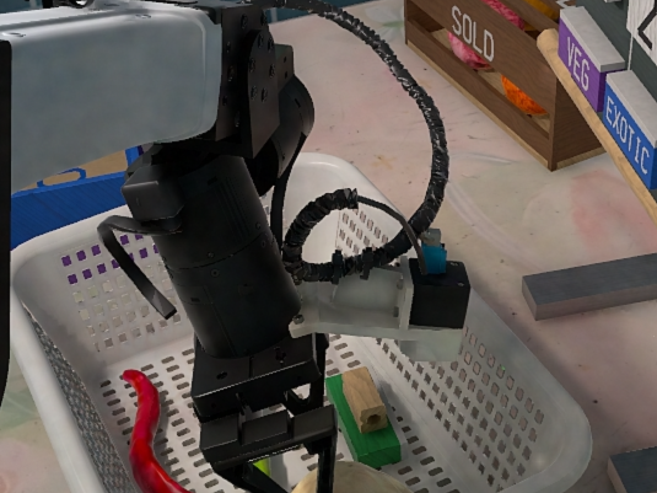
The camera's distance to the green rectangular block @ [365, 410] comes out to 749 mm.
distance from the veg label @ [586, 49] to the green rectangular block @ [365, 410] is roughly 266 mm
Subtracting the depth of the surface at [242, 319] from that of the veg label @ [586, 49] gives 132 mm.
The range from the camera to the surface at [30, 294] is 788 mm.
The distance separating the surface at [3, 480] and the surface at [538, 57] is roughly 528 mm.
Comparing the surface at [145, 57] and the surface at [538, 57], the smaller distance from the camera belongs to the surface at [145, 57].
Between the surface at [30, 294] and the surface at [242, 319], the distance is 254 mm.
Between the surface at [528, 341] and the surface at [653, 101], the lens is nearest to the surface at [653, 101].
